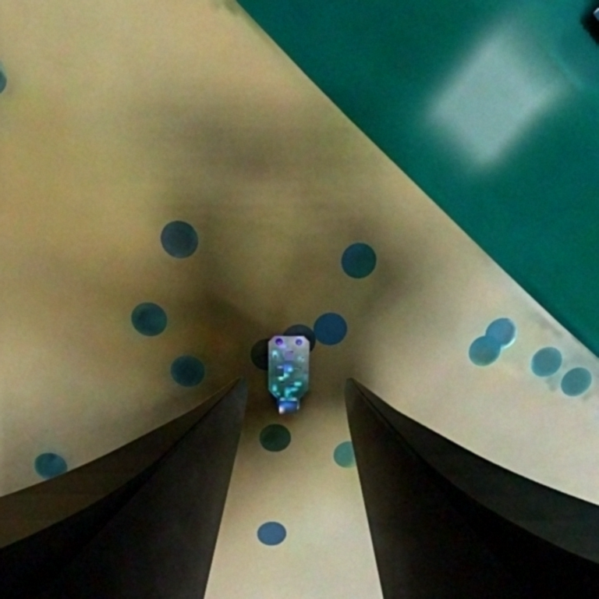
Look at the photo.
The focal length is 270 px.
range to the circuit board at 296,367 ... 0.14 m
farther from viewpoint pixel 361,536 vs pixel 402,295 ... Pixel 361,536
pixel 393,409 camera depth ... 0.07 m
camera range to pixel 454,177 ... 0.13 m
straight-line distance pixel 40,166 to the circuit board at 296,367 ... 0.15 m
